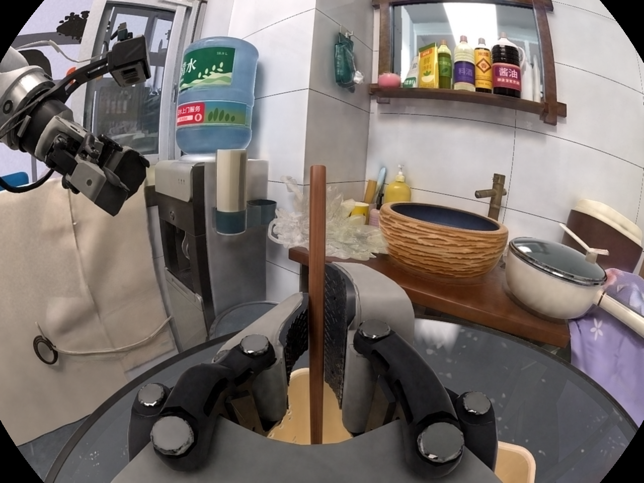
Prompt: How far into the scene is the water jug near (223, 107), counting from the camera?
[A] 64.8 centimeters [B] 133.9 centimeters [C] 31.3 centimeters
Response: A

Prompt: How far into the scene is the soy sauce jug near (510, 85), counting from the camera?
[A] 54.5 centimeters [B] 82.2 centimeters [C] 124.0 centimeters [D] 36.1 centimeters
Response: A

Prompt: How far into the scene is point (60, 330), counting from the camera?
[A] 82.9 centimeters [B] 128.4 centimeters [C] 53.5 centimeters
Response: C

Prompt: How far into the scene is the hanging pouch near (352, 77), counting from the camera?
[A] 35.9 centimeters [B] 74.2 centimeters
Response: B

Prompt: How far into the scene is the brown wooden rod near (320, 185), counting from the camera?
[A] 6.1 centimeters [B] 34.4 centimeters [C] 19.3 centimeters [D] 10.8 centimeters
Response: D

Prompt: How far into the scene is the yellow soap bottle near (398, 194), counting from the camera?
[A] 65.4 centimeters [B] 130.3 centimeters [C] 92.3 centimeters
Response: C

